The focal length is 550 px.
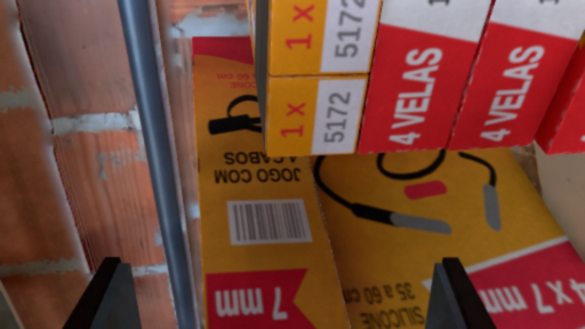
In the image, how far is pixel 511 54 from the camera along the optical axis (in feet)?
0.41

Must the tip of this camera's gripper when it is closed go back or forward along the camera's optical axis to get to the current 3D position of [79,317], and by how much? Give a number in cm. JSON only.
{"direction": "back", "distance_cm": 2.7}

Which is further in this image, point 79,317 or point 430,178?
point 430,178

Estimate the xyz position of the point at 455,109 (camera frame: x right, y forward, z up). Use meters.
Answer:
(0.040, 0.137, 0.014)

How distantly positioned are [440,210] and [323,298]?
0.11 metres

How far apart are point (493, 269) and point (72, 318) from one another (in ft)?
0.68

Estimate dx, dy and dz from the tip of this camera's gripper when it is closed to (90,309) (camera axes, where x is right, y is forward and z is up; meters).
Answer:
(-0.045, -0.024, 0.004)

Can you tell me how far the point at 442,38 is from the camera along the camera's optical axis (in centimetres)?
12.2

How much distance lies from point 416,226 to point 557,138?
15.4cm

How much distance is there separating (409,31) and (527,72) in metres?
0.03

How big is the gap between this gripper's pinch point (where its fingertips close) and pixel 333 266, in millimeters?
66

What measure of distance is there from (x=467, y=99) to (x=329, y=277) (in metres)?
0.10

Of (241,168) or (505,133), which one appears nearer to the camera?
(505,133)

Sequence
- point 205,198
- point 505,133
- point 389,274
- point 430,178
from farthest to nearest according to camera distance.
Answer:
point 430,178
point 389,274
point 205,198
point 505,133

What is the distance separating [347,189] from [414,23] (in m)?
0.19

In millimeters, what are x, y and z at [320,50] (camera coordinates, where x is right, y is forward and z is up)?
(6, 118, 24)

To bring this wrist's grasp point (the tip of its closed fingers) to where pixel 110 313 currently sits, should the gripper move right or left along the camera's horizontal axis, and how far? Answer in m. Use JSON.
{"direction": "left", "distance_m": 0.041}

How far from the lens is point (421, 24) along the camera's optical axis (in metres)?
0.12

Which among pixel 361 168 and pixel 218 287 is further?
pixel 361 168

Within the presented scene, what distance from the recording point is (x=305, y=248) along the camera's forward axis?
224mm

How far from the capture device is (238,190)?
24.2cm

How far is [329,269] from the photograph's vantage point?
0.22m

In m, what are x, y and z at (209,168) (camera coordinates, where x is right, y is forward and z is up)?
(-0.038, 0.250, -0.002)

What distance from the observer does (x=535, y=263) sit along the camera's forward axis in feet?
0.91

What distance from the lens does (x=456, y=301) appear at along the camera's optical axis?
5.35 inches

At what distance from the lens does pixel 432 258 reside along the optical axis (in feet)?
0.90

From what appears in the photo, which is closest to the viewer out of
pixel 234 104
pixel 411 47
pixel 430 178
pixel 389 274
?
pixel 411 47
